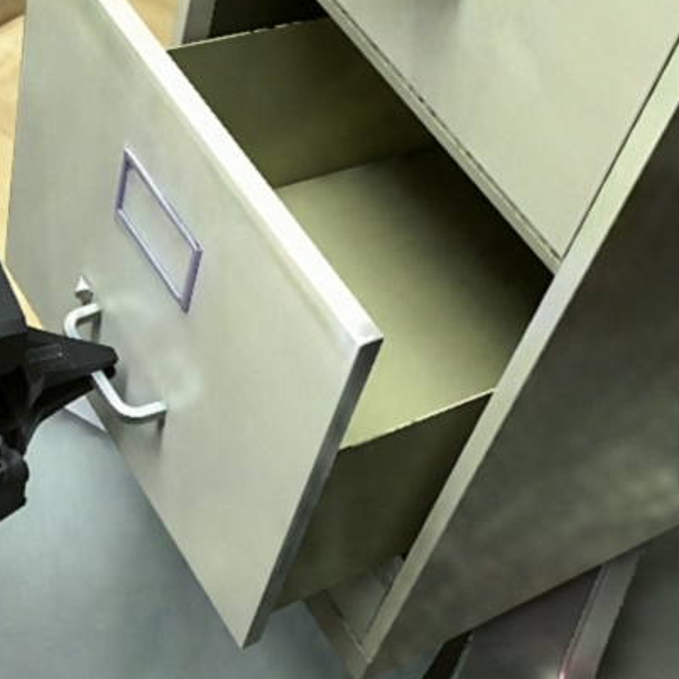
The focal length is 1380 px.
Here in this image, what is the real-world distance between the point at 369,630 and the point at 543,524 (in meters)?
0.143

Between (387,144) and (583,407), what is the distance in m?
0.412

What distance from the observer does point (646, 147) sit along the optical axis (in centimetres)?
61.8

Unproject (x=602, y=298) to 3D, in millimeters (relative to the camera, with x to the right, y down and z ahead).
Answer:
(135, -21, 710)

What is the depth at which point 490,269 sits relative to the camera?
44.06 inches

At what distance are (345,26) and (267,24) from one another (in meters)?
0.212

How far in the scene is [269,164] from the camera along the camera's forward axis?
1.089 m

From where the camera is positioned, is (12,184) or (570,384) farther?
(12,184)

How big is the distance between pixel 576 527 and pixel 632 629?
0.335 metres

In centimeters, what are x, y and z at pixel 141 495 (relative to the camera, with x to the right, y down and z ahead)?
(-17.4, 13.7, 120.4)

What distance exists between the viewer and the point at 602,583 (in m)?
1.128

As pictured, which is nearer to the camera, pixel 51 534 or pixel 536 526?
pixel 536 526

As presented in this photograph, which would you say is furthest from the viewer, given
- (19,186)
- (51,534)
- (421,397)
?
(51,534)

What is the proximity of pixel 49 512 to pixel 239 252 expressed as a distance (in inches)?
25.88

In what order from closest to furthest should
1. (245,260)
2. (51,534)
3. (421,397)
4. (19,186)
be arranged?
1. (245,260)
2. (19,186)
3. (421,397)
4. (51,534)

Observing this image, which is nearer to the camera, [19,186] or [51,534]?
[19,186]

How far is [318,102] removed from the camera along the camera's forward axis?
1064 millimetres

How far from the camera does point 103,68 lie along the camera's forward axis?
0.778 metres

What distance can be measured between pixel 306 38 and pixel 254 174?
334 mm

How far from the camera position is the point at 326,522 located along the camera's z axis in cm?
80.7

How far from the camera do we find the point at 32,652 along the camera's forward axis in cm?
149.3

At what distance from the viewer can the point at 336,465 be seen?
2.470 feet

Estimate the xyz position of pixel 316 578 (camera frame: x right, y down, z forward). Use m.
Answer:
(-0.014, 0.151, 0.868)
